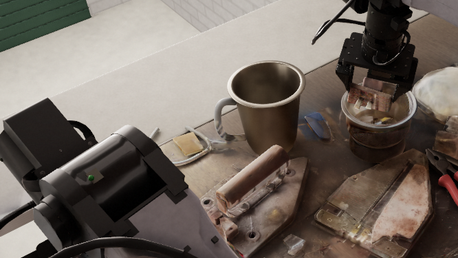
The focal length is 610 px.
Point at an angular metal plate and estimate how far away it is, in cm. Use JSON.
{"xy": [394, 210], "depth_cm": 103.0}
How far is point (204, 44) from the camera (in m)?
1.50
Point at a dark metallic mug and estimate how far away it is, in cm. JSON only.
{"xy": [262, 114], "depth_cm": 108.2}
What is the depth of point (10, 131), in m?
0.45
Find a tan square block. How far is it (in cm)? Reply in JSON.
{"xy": [192, 146], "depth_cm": 121.1}
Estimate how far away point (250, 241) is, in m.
1.01
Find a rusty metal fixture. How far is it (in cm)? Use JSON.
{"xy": [240, 203], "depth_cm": 106.6}
